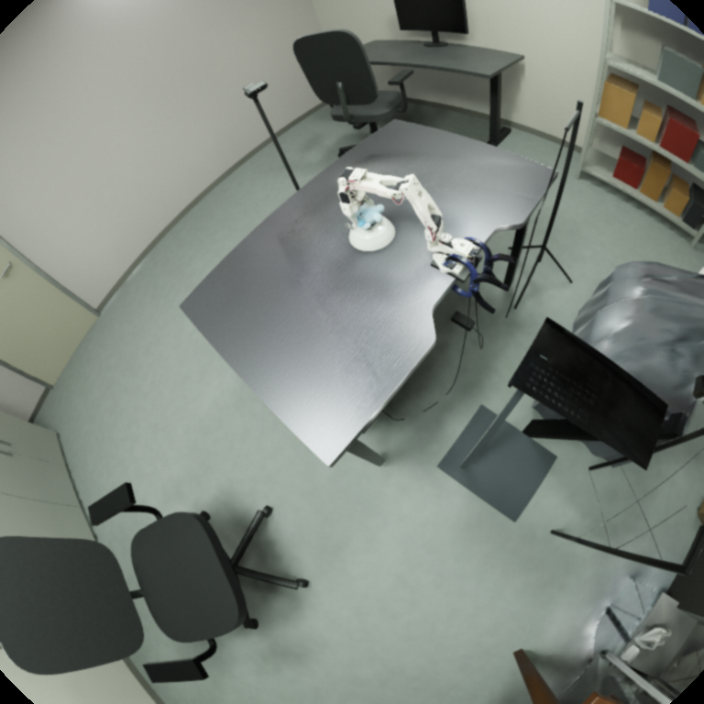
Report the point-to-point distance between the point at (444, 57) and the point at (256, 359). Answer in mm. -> 2318 millimeters
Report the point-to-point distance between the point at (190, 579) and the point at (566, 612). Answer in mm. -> 1490 millimeters
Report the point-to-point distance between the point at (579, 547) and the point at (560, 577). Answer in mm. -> 151 millimeters
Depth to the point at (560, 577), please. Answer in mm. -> 932 millimeters
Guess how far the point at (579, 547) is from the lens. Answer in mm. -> 962 millimeters
